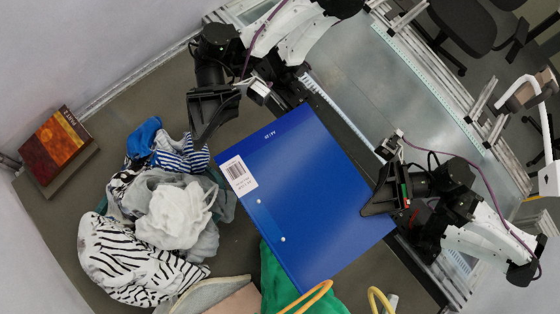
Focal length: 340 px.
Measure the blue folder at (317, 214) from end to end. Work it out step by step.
Physical size ≈ 31.3 cm
Edges: (260, 128), (350, 263)
Apparent size = √((350 - 260)² + (263 - 128)²) = 162 px
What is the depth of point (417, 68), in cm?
109.1
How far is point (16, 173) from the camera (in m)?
0.779
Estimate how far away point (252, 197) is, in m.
0.618
